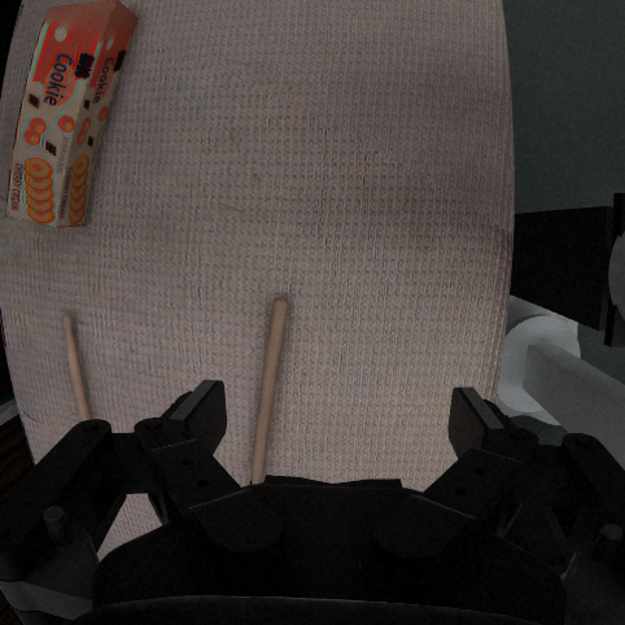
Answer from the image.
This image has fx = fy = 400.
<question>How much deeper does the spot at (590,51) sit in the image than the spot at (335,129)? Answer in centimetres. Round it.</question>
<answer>49 cm</answer>
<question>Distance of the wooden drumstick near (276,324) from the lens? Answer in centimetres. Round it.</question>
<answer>38 cm</answer>
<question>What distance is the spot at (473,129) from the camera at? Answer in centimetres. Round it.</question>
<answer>34 cm</answer>
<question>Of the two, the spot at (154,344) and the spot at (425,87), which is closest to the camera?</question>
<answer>The spot at (425,87)</answer>
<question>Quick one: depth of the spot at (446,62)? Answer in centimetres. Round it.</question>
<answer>33 cm</answer>
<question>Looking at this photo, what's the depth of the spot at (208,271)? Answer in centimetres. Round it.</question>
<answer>39 cm</answer>
